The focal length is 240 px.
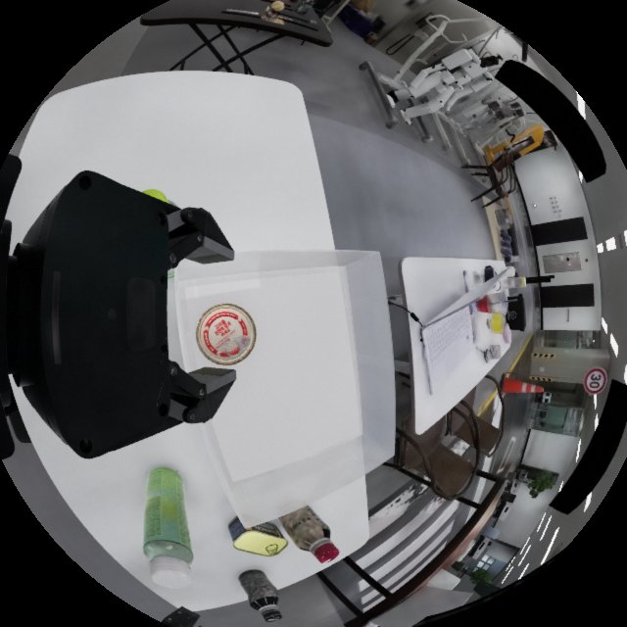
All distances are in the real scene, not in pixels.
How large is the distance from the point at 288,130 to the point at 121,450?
23.21 inches

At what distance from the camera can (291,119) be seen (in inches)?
13.87

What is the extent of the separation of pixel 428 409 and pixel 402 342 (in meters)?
0.952

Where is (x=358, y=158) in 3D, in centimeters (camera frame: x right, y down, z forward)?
(32.8, -114.4, 147.1)

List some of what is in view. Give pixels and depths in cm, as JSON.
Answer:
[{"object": "drink cup", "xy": [495, 304], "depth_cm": 75.8}, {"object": "round can", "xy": [214, 330], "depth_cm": 26.4}, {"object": "black-capped bottle", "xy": [259, 575], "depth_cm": 26.4}, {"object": "green bottle", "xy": [171, 525], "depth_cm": 14.3}, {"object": "chair", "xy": [446, 478], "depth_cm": 101.0}, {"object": "red-capped bottle", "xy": [297, 521], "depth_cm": 28.0}]

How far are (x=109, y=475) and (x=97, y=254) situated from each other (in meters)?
0.380

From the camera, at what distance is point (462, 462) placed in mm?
1069

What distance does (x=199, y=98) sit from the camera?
0.262 meters

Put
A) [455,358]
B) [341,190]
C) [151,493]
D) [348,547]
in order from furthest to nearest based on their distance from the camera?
[341,190] → [455,358] → [348,547] → [151,493]

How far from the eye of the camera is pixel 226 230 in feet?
0.993

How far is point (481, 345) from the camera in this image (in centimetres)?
93.6

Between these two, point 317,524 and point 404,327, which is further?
point 404,327

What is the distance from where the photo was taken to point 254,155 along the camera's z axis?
0.319 metres

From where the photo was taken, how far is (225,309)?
271mm

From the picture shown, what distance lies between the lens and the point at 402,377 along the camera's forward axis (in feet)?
5.316

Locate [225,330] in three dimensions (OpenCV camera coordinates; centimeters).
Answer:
(-10.5, 2.1, 27.1)

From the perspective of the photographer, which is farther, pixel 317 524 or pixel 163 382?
pixel 317 524

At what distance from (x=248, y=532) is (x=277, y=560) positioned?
217 mm
